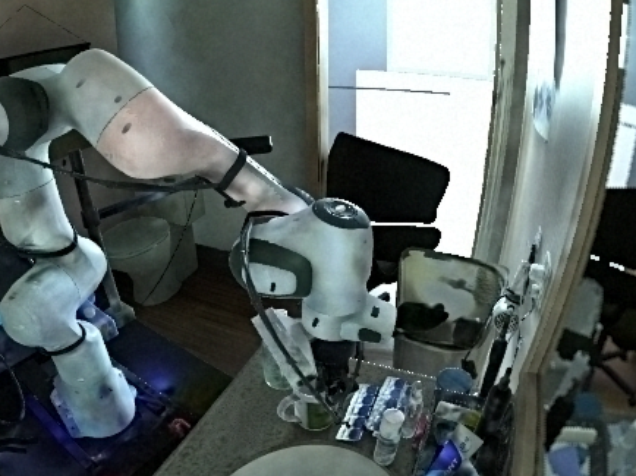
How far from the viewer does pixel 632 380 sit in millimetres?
296

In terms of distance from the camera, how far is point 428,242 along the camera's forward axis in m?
1.893

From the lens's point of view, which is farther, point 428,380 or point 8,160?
point 428,380

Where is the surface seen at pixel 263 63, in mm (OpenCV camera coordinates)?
(-279, -911, 2144)

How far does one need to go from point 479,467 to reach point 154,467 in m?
0.616

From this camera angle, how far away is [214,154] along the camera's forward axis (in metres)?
0.570

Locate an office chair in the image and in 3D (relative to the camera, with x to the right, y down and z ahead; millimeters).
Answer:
(375, 177), at (288, -296, 2140)

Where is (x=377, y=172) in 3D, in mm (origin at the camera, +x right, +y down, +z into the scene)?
(294, -323, 2123)

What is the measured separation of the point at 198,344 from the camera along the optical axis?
2232 millimetres

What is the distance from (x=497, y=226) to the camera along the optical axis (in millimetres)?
1940

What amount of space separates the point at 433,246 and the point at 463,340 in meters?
0.651

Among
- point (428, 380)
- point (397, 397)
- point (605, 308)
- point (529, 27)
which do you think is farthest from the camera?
point (529, 27)

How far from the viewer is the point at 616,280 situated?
393 mm

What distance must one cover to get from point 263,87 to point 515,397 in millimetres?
1935

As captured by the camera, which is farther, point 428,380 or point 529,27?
point 529,27

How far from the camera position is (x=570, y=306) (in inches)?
22.04

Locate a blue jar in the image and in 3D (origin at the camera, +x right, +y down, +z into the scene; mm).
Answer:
[450, 378], at (257, 270, 787)

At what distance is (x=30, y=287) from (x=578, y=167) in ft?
2.994

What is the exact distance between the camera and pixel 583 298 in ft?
1.649
